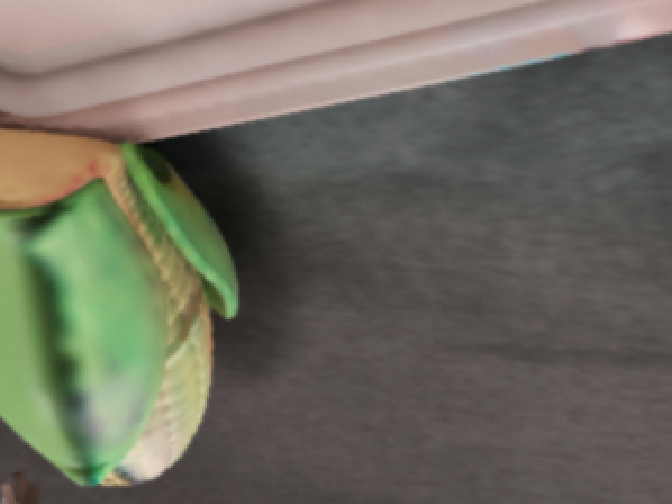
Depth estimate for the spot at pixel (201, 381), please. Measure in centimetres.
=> Estimated at 22.8cm.
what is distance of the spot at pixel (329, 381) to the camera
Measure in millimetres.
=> 266mm from the camera.
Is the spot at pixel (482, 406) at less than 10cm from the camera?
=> no
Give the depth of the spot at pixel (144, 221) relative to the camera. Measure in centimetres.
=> Roughly 20.6cm.
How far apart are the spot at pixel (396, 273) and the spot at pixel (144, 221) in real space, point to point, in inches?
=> Close to 1.9in.
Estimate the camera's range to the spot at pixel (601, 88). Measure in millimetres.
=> About 187mm.
